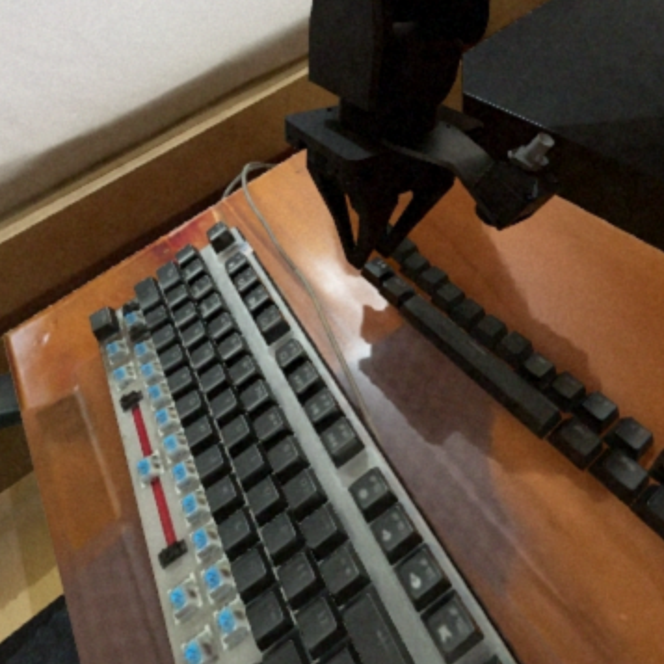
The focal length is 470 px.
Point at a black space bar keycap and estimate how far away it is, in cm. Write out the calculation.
Position in the image: (464, 352)
Edges: (407, 300), (553, 427)
Span in pixels = √((553 - 407)² + (427 - 300)²) = 194 px
Real span ≈ 11.6 cm
Depth = focal length × real span / span in pixels = 470 × 11.6 / 194 = 28.1 cm
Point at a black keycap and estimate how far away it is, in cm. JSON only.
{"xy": [612, 460], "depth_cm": 23.8}
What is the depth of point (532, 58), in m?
0.55
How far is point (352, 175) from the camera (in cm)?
23.1
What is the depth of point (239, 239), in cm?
35.6
